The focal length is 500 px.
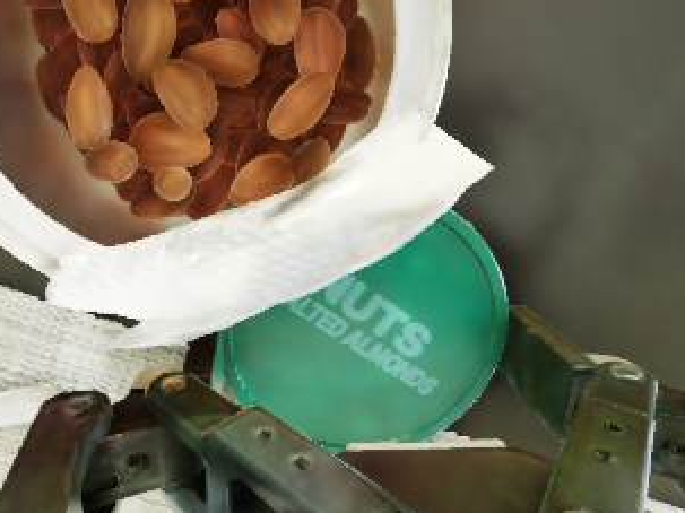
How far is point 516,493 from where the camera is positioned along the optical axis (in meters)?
0.089

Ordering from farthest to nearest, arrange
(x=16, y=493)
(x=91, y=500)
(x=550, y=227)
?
(x=550, y=227) > (x=91, y=500) > (x=16, y=493)

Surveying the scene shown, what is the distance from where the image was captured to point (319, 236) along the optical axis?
8.1 centimetres

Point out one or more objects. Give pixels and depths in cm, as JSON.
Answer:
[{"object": "almond", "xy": [139, 48], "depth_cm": 9.5}]

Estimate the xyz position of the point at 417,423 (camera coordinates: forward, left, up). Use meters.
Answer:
(0.167, -0.022, -0.052)

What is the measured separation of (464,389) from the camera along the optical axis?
0.166m

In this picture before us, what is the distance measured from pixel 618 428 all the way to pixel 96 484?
0.328 feet

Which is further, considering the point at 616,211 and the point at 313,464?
the point at 616,211

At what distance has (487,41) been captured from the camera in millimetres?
141

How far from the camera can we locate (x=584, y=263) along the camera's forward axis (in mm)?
168

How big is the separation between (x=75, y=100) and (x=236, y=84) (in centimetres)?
3.2

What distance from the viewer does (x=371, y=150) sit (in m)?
0.084

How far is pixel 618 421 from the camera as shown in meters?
0.099

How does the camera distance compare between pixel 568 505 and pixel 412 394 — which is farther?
pixel 412 394

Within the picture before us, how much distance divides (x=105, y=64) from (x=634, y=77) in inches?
5.56

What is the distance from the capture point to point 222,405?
0.100 m

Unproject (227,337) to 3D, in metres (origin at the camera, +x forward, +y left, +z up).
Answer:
(0.145, 0.035, -0.024)

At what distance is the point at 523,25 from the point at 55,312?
155 mm
